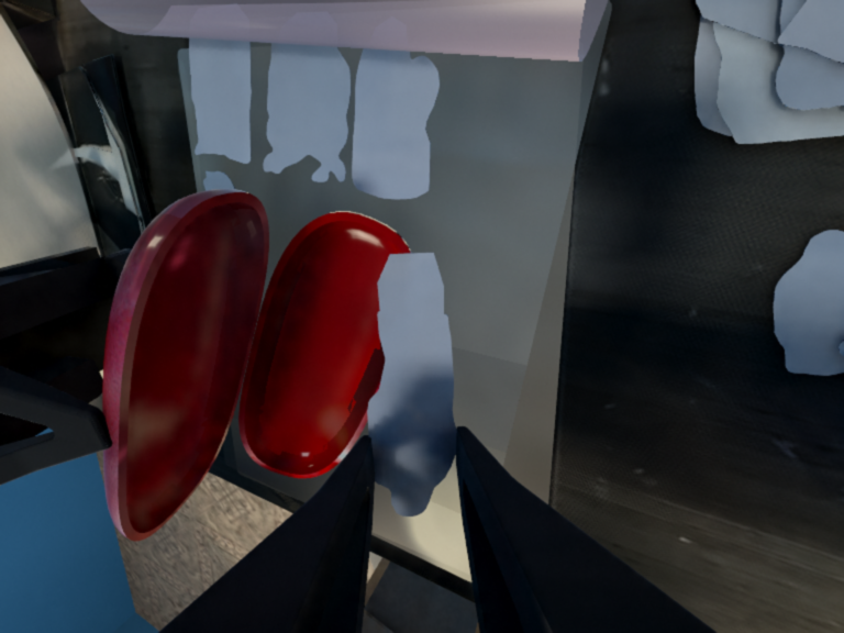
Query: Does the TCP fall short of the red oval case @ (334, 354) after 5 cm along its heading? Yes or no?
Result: Yes
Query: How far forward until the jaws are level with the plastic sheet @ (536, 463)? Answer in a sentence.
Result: The plastic sheet @ (536, 463) lies ahead of the gripper tips, along the gripper axis, by 4.5 cm.
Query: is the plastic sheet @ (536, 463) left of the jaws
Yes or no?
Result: No
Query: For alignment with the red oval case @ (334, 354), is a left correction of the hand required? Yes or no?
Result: Yes
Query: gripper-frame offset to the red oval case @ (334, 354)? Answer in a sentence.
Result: In the end effector's own frame, reaching the red oval case @ (334, 354) takes a move of 4.3 cm left, 1.7 cm down and 8.9 cm forward.
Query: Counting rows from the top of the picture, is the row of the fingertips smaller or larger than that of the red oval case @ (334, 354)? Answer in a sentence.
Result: The row number is larger for the fingertips.
